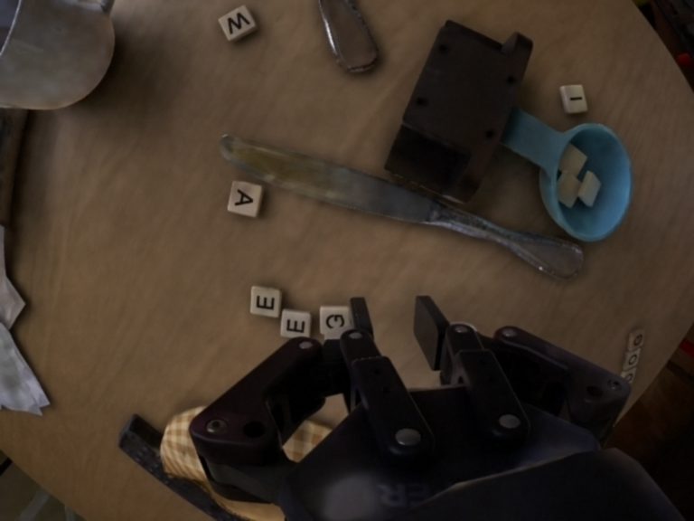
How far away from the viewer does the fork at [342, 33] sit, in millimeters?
About 164 millimeters.

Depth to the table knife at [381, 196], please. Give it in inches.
It's 7.5 inches away.

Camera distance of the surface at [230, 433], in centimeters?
The depth is 7.3 centimeters.

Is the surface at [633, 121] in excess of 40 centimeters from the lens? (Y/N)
N

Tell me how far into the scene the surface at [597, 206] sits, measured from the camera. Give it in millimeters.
187 millimeters.

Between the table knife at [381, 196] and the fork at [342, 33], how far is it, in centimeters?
I'd say 9.9 centimeters.

